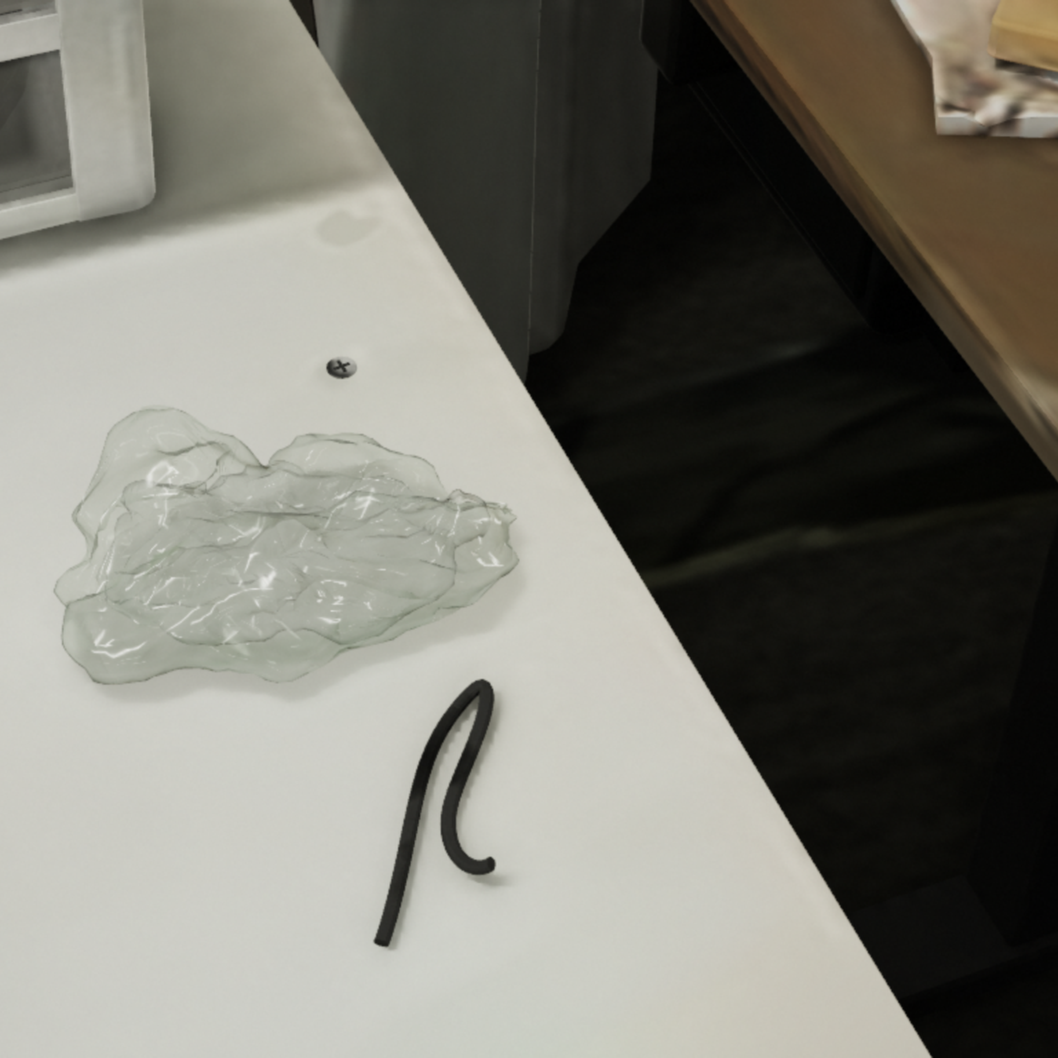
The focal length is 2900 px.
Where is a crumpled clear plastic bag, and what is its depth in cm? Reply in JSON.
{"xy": [250, 599], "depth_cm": 60.6}
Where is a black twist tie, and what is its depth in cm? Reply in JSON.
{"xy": [386, 923], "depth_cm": 56.8}
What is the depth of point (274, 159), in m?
0.73
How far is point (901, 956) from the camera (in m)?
1.49
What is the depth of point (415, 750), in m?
0.60
